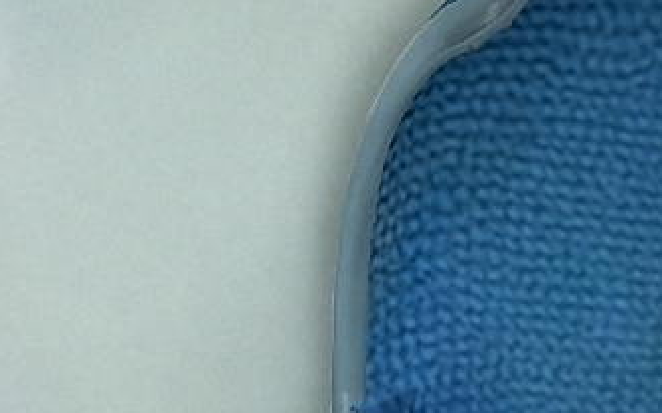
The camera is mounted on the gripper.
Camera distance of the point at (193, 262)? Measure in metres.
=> 0.125 m from the camera.
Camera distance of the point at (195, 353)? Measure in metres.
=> 0.128 m from the camera.
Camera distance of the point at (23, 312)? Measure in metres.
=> 0.125 m from the camera.
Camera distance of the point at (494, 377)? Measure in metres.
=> 0.118 m from the camera.
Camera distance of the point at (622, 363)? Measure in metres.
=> 0.118 m from the camera.
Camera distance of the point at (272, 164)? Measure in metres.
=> 0.124 m from the camera.
